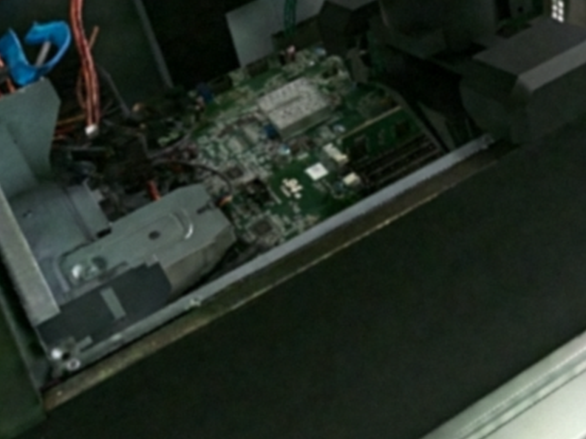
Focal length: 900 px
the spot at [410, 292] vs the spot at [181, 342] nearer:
spot at [181, 342]
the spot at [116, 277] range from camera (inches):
15.2
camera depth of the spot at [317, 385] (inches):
15.9
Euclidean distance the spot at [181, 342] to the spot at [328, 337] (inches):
2.8
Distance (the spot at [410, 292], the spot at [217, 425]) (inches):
4.0
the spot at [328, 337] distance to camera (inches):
15.3
